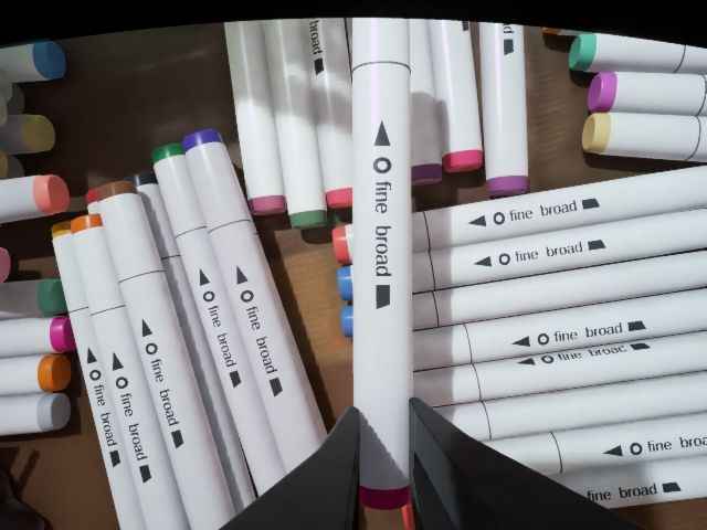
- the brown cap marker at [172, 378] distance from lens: 6.5 in
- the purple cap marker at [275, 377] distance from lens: 6.3 in
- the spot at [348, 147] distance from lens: 6.9 in
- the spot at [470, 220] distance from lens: 6.7 in
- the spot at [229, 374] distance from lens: 6.9 in
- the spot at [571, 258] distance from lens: 6.6 in
